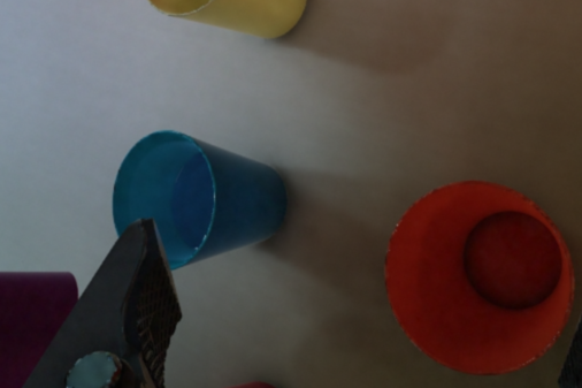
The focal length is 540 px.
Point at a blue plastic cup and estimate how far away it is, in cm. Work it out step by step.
Pixel: (192, 221)
Opposite edges: (116, 179), (271, 236)
Size in pixels = sqrt((271 - 116)^2 + (236 - 179)^2) = 165 px
Actual size ≈ 9.6 cm
Distance = focal length * actual size / size in pixels = 540 * 9.6 / 165 = 31.4 cm
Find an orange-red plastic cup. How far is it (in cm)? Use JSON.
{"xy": [462, 264], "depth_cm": 29.1}
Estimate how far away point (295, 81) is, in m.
0.353
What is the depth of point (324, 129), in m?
0.340
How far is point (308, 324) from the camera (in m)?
0.335
